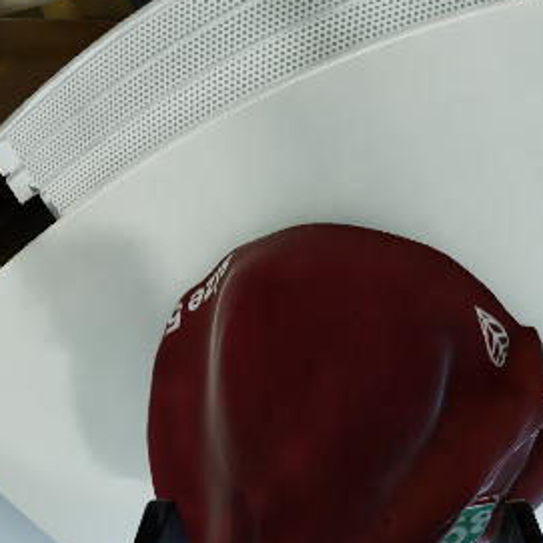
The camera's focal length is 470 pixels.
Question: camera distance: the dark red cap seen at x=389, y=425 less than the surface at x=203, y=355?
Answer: Yes.

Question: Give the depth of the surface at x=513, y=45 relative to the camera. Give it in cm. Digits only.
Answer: 14.8

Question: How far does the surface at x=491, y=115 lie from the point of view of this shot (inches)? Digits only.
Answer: 6.3

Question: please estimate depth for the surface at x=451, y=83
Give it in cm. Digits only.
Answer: 16.0

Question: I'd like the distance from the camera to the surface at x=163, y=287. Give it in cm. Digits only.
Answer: 21.9

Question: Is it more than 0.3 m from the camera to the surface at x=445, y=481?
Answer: No.

